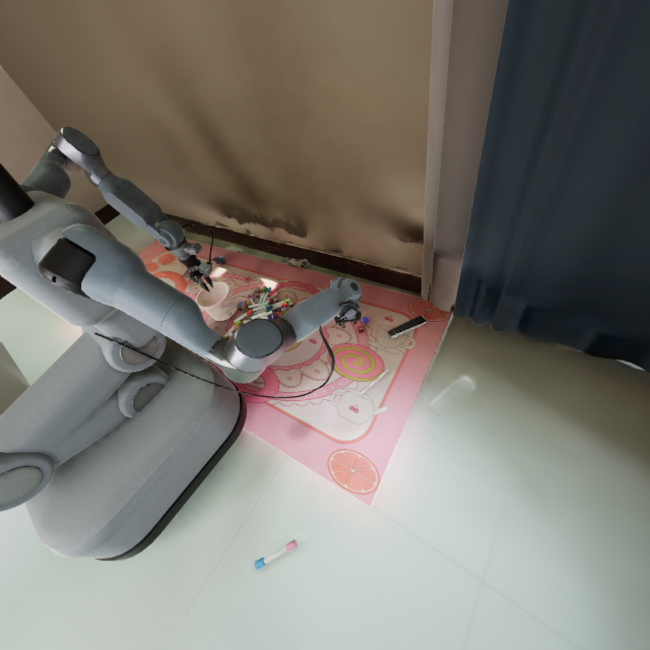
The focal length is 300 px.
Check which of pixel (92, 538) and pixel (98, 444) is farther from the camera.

pixel (98, 444)

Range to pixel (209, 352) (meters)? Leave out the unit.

0.567

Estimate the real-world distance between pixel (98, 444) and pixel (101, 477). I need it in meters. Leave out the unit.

0.108

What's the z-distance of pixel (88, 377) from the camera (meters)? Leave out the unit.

0.765

